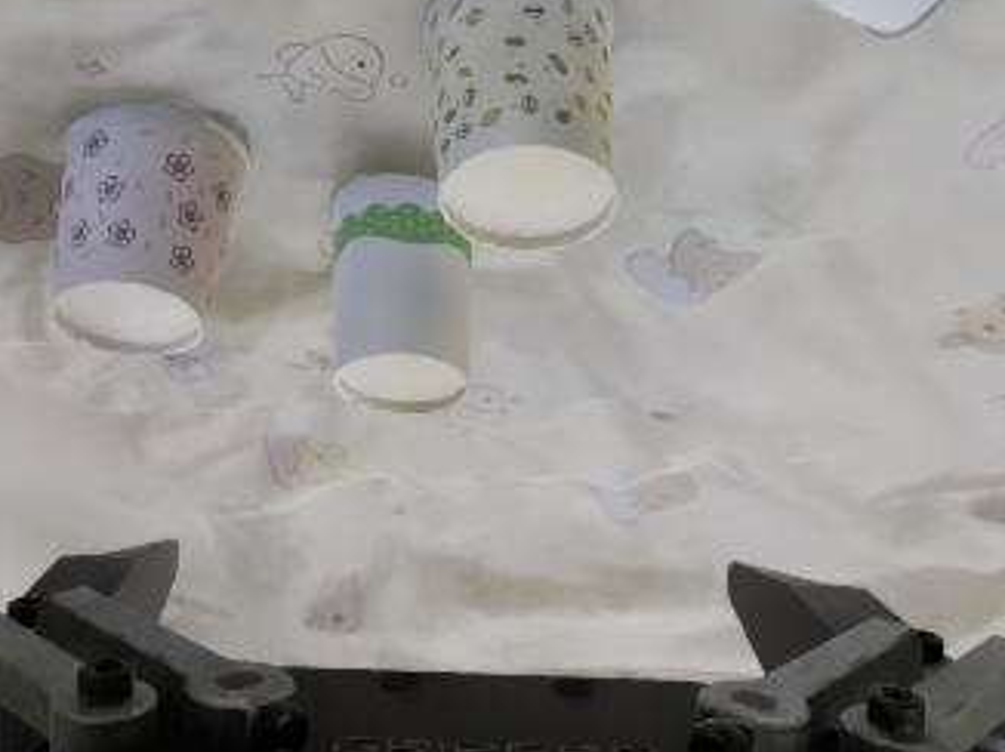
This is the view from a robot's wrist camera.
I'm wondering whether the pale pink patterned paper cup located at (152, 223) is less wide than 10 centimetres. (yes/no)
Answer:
yes
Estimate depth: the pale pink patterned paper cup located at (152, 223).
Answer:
39.6 centimetres
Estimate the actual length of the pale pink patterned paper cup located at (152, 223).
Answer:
9.4 centimetres
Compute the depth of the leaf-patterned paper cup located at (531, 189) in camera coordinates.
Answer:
34.4 centimetres
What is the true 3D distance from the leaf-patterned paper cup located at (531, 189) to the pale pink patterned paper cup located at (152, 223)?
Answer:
13.7 centimetres
